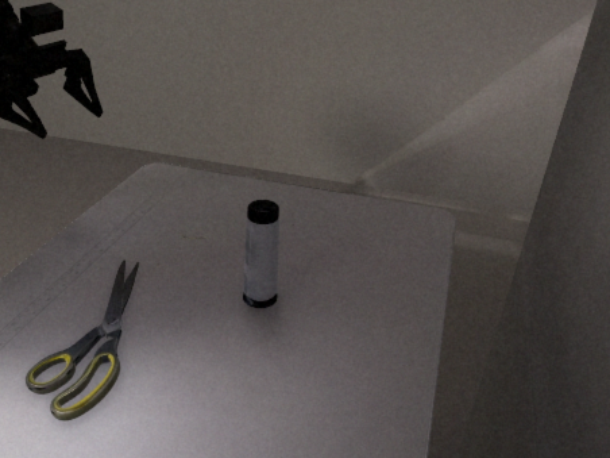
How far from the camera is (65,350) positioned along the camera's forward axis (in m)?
0.56

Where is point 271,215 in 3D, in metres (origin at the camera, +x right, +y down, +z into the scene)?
(-0.038, -0.014, 0.579)

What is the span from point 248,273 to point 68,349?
0.21 m

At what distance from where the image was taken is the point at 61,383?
52.8 centimetres

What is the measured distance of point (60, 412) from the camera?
492 millimetres

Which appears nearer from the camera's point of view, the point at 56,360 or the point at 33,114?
the point at 56,360

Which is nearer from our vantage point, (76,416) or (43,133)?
(76,416)

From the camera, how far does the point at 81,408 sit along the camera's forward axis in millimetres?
498

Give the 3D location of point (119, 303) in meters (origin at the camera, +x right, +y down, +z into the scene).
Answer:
(-0.227, 0.091, 0.633)

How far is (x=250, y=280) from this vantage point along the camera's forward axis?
0.62 meters

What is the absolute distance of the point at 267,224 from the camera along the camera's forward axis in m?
0.58

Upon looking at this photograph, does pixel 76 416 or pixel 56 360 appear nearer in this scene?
pixel 76 416

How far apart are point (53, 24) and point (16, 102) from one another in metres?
0.10

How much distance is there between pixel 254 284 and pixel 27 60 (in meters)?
0.41

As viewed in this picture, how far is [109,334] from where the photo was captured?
0.58 meters

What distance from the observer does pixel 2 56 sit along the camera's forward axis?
63.3 centimetres

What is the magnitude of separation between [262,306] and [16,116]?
394 mm

